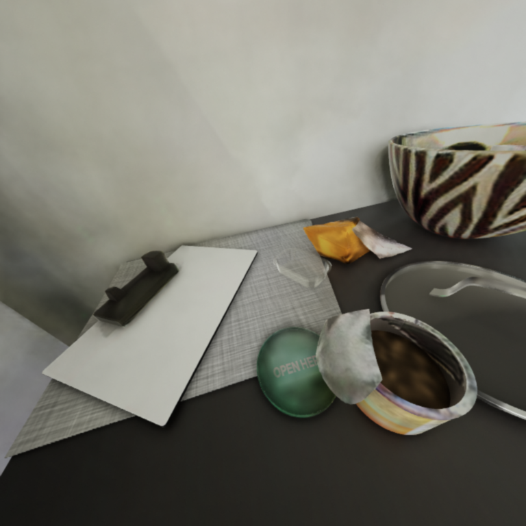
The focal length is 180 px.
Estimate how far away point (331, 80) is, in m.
0.339
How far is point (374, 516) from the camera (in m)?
0.129
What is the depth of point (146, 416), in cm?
18.4
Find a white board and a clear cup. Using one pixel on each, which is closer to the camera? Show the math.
White board: at (153, 367), depth ≈ 22.2 cm
Clear cup: at (290, 264), depth ≈ 34.9 cm
Compare the depths: 22.2 < 34.9
Answer: white board
